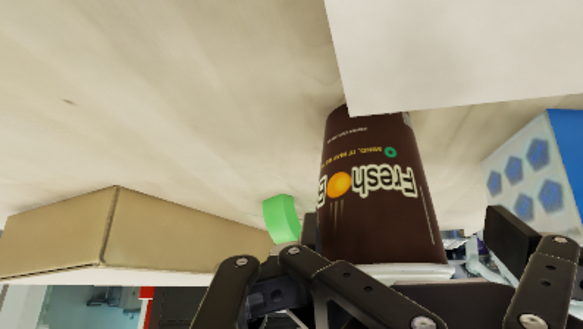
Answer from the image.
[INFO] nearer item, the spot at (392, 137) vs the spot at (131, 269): The spot at (392, 137)
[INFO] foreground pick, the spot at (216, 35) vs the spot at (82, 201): The spot at (216, 35)
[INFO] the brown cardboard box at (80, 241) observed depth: 0.34 metres
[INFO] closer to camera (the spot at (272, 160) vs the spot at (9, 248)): The spot at (272, 160)
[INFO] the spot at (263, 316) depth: 0.11 metres
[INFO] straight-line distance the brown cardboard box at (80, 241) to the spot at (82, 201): 0.05 metres
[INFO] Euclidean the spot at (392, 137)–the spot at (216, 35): 0.11 metres
